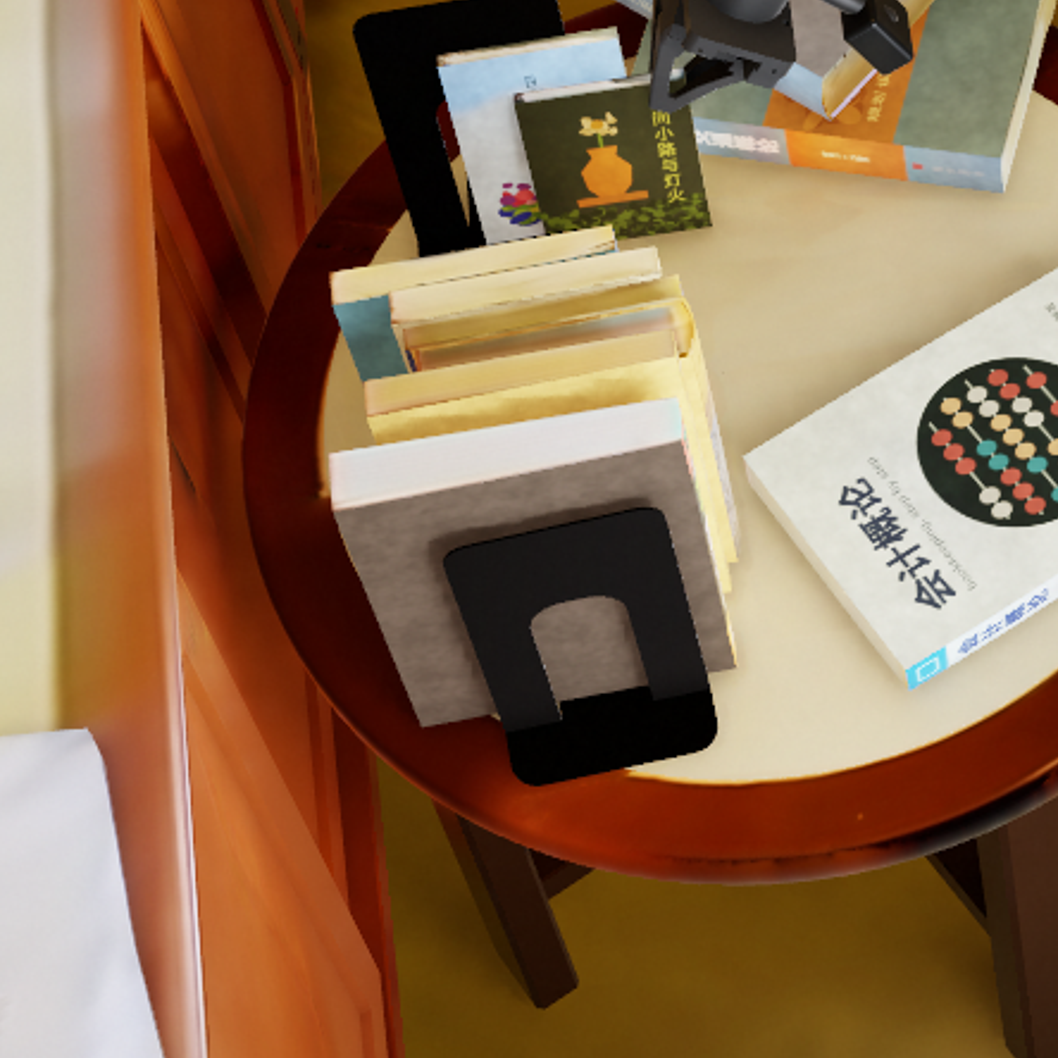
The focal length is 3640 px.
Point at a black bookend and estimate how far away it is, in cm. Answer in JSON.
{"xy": [530, 711], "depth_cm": 200.8}
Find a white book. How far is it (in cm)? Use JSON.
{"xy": [937, 565], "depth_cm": 200.6}
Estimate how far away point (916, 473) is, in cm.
203.7
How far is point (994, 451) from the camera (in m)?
2.035
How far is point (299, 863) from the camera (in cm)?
208.0
